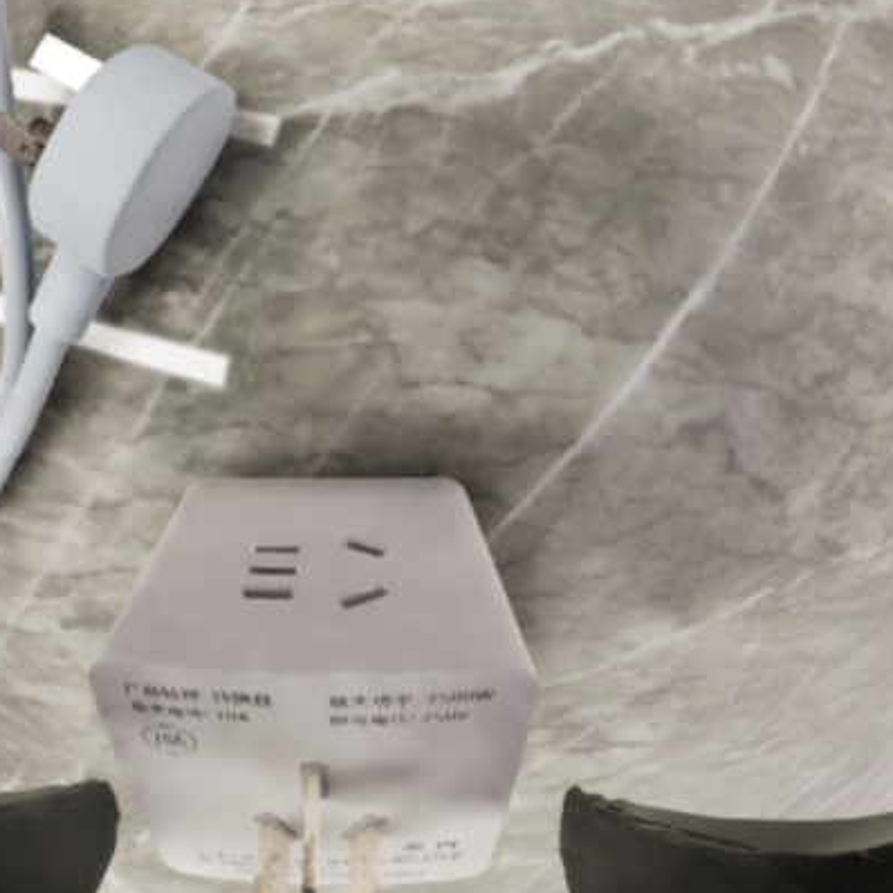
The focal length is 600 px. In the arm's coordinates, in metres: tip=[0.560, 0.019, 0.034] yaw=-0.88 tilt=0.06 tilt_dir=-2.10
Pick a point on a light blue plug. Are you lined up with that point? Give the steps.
Light blue plug: pixel (120, 185)
Spot straight below the gripper: (336, 618)
Gap right in the image ≈ -0.027 m
Gap up in the image ≈ 0.095 m
Image right, in the arm's axes = (cos(yaw), sin(yaw)) = (cos(-0.88), sin(-0.88)) = (0.637, -0.771)
Image up, in the arm's axes = (-sin(yaw), cos(yaw)) = (0.771, 0.637)
Move = gap right × image right + gap up × image up = -0.027 × (0.637, -0.771) + 0.095 × (0.771, 0.637) = (0.056, 0.081) m
Target = tip + move = (0.560, 0.019) + (0.056, 0.081) = (0.616, 0.100) m
Length of the move = √(0.056² + 0.081²) = 0.098 m
Lined up (within 0.02 m)? 0.098 ≥ 0.02, so no
